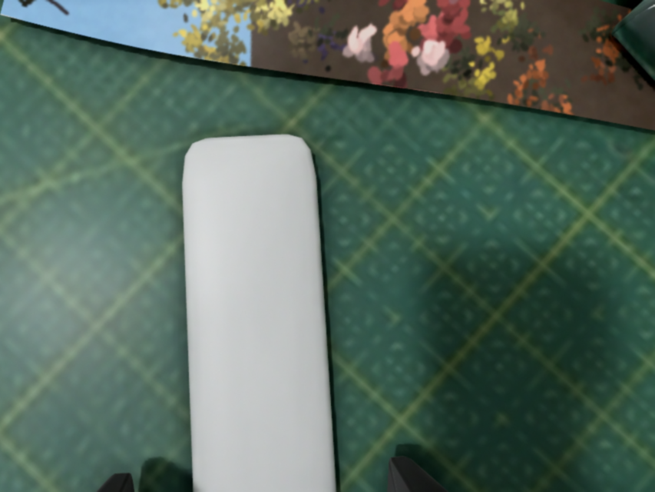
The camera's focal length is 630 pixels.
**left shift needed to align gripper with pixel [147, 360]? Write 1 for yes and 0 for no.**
1

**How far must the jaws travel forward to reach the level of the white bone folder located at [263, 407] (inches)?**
~0.3 inches

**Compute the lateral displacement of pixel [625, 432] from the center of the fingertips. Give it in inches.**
2.5 inches to the right

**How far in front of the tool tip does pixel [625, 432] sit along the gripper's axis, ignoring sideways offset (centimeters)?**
~0.8 centimeters

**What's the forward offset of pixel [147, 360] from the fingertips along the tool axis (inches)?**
~0.7 inches

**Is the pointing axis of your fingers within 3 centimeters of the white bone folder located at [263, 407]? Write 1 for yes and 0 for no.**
1

